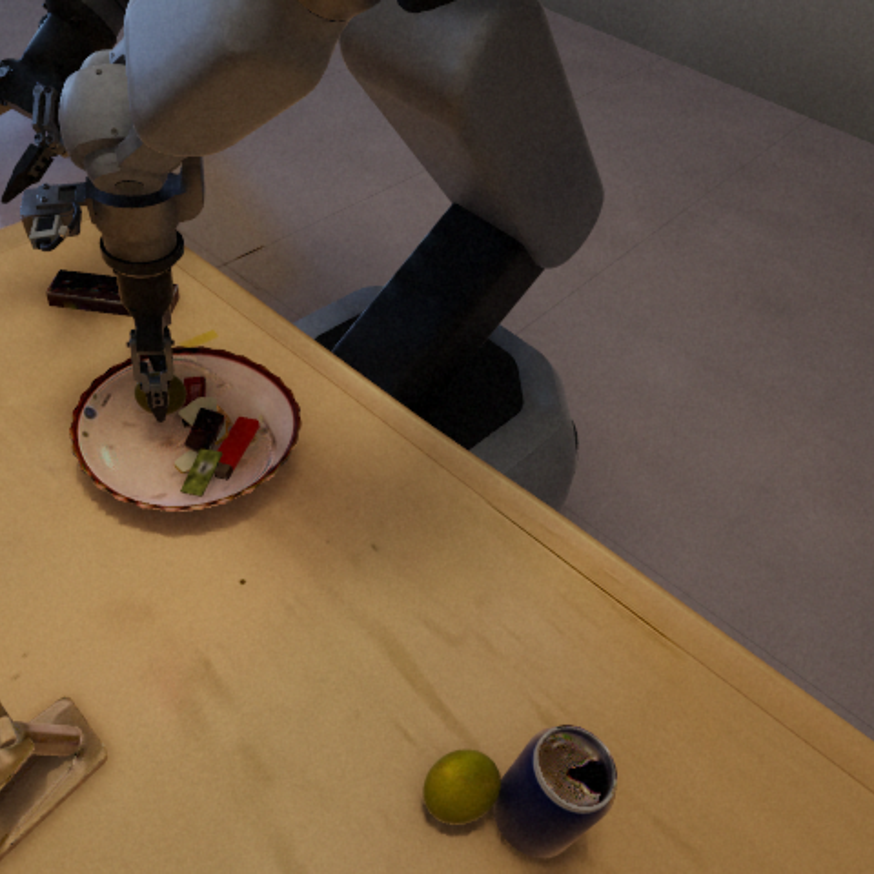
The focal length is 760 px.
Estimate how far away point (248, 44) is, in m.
0.415
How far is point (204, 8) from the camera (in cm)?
42.5
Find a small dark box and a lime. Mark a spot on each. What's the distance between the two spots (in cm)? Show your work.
Small dark box: pixel (208, 425), depth: about 78.8 cm
Lime: pixel (472, 782), depth: about 57.0 cm
Difference across the image: about 36.6 cm
Depth difference = 78.8 - 57.0 = 21.8 cm
Straight-line distance = sqrt(difference across the image^2 + depth difference^2) = sqrt(36.6^2 + 21.8^2) = 42.6 cm
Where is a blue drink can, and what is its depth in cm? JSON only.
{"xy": [583, 791], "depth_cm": 52.0}
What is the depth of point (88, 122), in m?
0.550
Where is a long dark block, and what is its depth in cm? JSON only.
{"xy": [71, 295], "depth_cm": 93.5}
